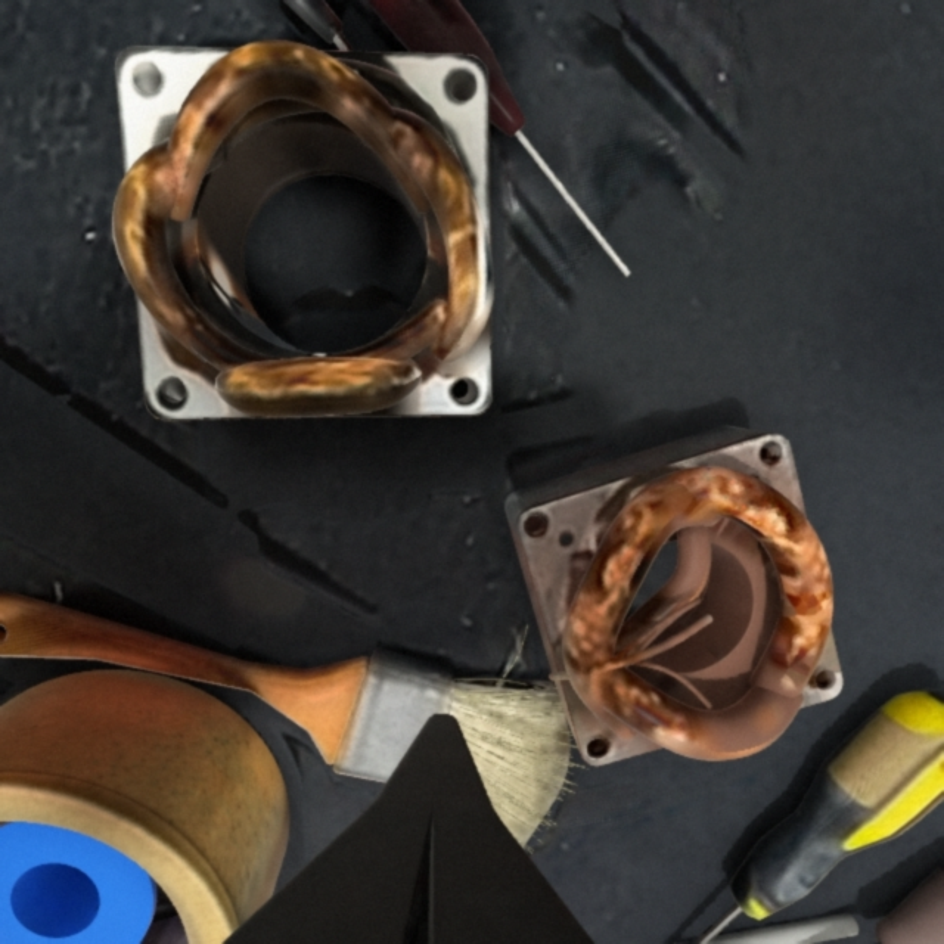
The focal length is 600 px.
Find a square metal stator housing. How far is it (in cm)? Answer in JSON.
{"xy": [177, 254], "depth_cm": 13.4}
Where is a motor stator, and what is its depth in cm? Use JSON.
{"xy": [772, 664], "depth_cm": 15.7}
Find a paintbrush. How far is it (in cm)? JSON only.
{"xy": [354, 710], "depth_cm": 18.1}
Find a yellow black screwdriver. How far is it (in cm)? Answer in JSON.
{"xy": [865, 773], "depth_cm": 18.7}
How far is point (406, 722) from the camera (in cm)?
18.1
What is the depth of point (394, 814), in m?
0.07
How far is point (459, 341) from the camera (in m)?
0.13
